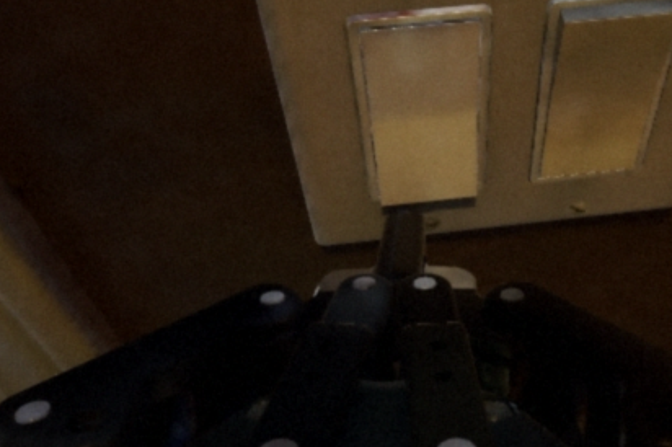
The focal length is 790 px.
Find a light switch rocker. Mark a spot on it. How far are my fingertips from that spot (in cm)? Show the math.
Where the fingertips would meet: pixel (406, 248), depth ≈ 21.2 cm
Light switch rocker: pixel (434, 62), depth ≈ 18.5 cm
Ahead = object depth − fingertip depth = 18.5 − 21.2 = -2.7 cm
Right of the fingertips ≈ 0.8 cm
Down from the fingertips ≈ -4.6 cm
Straight-line distance = √(ahead² + right² + down²) = √((-2.7)² + 0.8² + (-4.6)²) = 5.4 cm
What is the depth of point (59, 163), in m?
0.207
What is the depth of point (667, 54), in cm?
19.5
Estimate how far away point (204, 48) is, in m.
0.184
